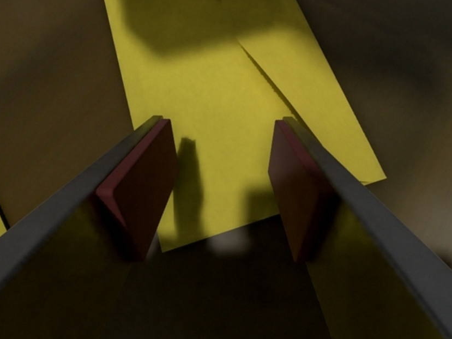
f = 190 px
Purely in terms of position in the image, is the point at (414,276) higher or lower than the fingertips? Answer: Lower
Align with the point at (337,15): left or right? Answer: Right
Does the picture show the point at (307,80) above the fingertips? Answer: Yes
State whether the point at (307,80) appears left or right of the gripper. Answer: Right
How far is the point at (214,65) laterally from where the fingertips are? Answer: 6 millimeters left
